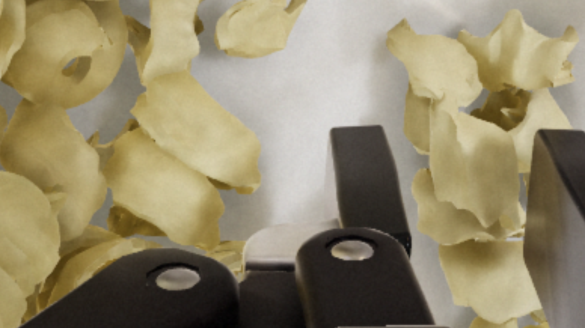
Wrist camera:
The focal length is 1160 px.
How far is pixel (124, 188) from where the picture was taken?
It's about 17.1 cm away.

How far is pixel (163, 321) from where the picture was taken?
It's about 10.9 cm away.

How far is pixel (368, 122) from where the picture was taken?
It's about 19.3 cm away.

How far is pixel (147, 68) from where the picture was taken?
It's about 17.0 cm away.

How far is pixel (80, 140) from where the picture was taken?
It's about 17.1 cm away.

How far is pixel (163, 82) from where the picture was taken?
It's about 17.2 cm away.

